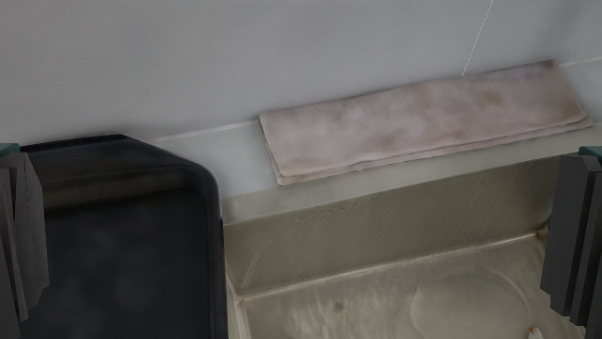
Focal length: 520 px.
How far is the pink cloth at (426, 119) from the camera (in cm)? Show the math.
Physical size: about 27.7 cm
Edge pixels: (268, 150), (573, 92)
Size in pixels = sqrt((573 - 268)^2 + (150 - 92)^2) = 310 px
Depth = focal length * physical size / size in pixels = 520 * 27.7 / 310 = 46.5 cm
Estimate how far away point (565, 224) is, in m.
0.076
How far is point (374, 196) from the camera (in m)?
0.425
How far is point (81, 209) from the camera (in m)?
0.412
